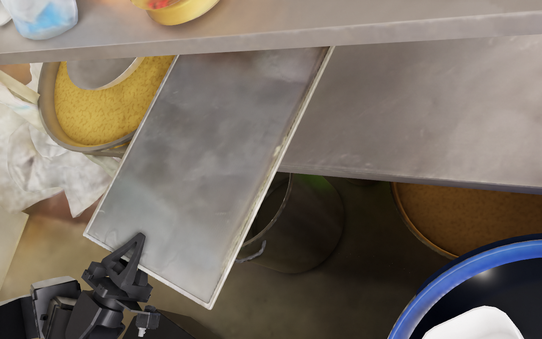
[request] Which is farther from the spot the photo was taken from, the spot at pixel [508, 203] or the flat metal plate at [182, 137]? Answer in JSON.
[reply] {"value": "spot at pixel [508, 203]"}
[request] How far from the camera would you say the spot at pixel [141, 66] is, in centimeters? Answer in JSON.
[reply] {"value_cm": 119.5}
[request] Could you check if the spot at pixel [302, 101] is closer to the camera than 100 cm? Answer in JSON.
[reply] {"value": true}
[request] How far back from the lens is the spot at pixel [352, 257], in centimeters? Answer in JSON.
[reply] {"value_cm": 182.5}
[request] Distance of the spot at pixel [267, 234] from camera < 80 cm? Answer in JSON.
[reply] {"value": false}
[request] hey which is further back, the spot at pixel [125, 272] or the spot at pixel [340, 112]
Answer in JSON.
[reply] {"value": "spot at pixel [340, 112]"}
[request] how far the spot at pixel [352, 257] from the flat metal plate at [182, 137]
Answer in centimeters. Answer in JSON.
[reply] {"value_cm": 105.6}
[request] what is distance between the spot at pixel [302, 101] and the spot at pixel [141, 66]
Answer in centimeters. Answer in JSON.
[reply] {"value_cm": 50.9}
